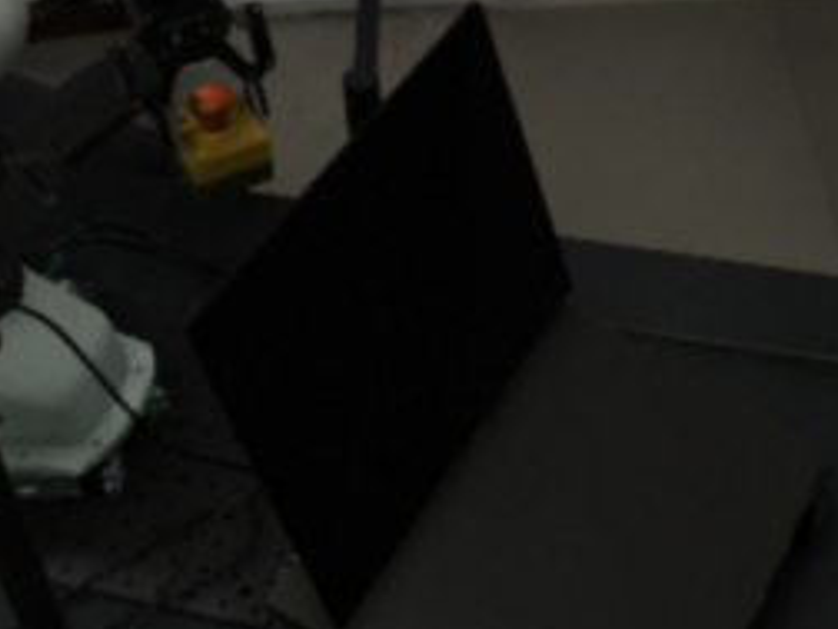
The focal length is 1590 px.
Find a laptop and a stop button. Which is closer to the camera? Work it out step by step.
Laptop: at (473, 420), depth ≈ 112.6 cm
Stop button: at (234, 148), depth ≈ 136.2 cm
Depths: 112.6 < 136.2
Answer: laptop
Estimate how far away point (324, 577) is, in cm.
99.6
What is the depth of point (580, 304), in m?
1.393
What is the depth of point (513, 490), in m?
1.114
